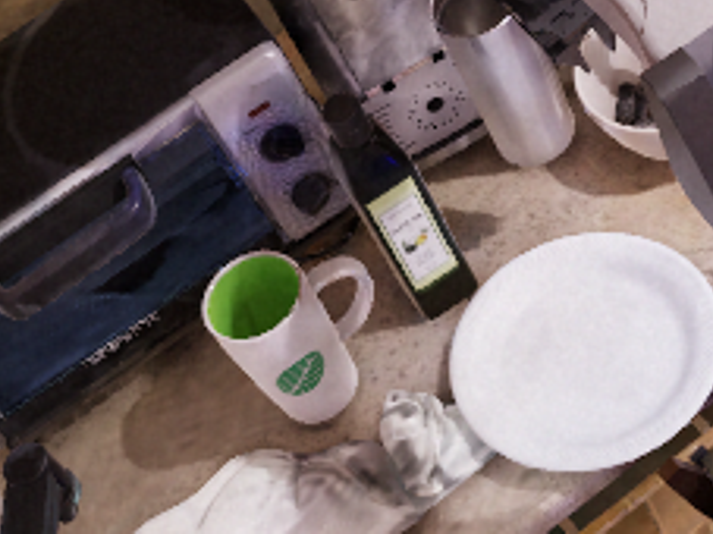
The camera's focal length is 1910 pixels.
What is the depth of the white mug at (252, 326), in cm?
157.6
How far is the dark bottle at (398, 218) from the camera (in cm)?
151.2
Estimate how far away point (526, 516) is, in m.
1.46
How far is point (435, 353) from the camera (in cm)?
157.6
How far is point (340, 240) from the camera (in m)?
1.67
